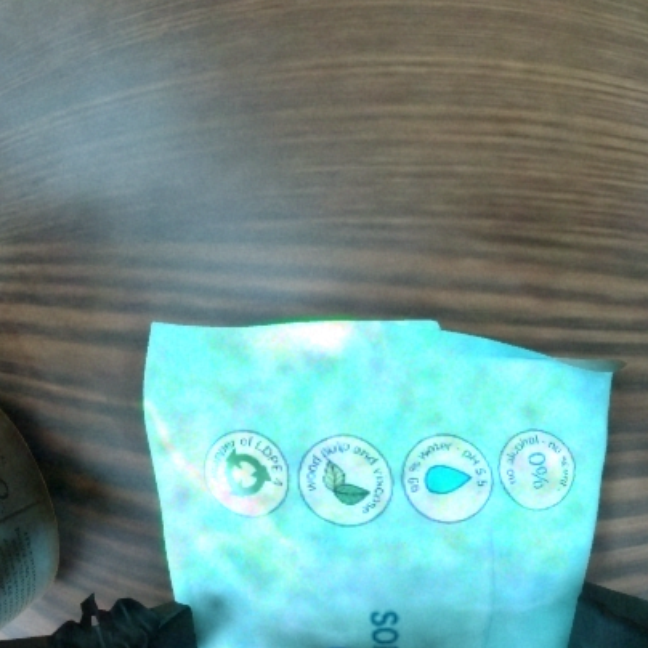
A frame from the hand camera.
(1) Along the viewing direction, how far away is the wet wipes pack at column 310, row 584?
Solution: Approx. 53 mm.
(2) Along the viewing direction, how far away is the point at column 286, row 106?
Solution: Approx. 81 mm.
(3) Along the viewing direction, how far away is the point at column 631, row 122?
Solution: Approx. 68 mm.
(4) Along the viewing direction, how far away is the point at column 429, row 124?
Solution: Approx. 76 mm.
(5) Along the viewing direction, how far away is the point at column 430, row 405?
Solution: Approx. 63 mm.
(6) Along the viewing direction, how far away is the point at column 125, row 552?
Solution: Approx. 89 mm.
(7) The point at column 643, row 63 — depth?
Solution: Approx. 67 mm.
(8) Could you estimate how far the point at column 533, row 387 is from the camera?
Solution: Approx. 63 mm.
